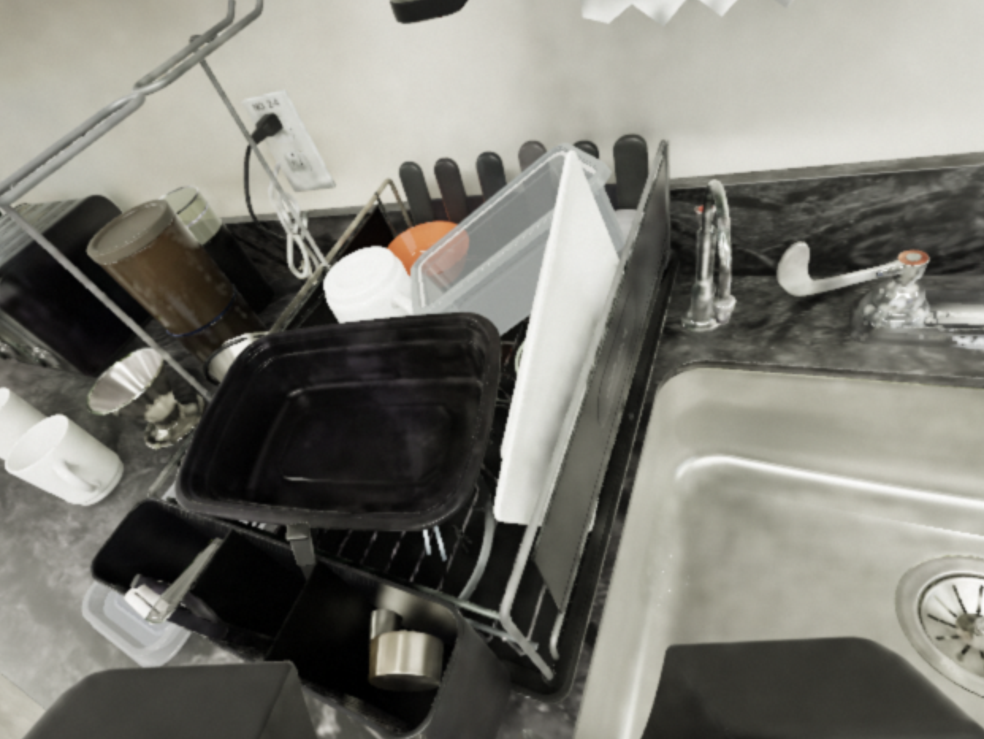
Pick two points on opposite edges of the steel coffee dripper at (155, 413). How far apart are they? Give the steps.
Real size ≈ 12.9 cm
Edges: (109, 367), (182, 440)
Size in the image = √((182 - 109)² + (440 - 367)²) = 103 px
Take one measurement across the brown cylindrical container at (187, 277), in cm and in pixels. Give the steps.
Real size ≈ 9.7 cm
Edges: (146, 310), (211, 258)
Size in the image = √((211 - 146)² + (310 - 258)²) = 83 px
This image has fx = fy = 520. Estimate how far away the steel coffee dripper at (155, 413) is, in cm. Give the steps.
Depth = focal length · real size / size in the image = 520 · 12.9 / 103 = 65.1 cm
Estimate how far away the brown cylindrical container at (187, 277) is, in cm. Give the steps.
Depth = focal length · real size / size in the image = 520 · 9.7 / 83 = 60.8 cm
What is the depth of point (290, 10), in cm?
49.5
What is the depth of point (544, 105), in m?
0.477
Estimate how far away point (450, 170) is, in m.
0.516
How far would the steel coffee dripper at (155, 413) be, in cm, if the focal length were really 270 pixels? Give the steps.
Depth = focal length · real size / size in the image = 270 · 12.9 / 103 = 33.8 cm
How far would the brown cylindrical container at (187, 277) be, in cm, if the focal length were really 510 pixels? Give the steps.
Depth = focal length · real size / size in the image = 510 · 9.7 / 83 = 59.6 cm
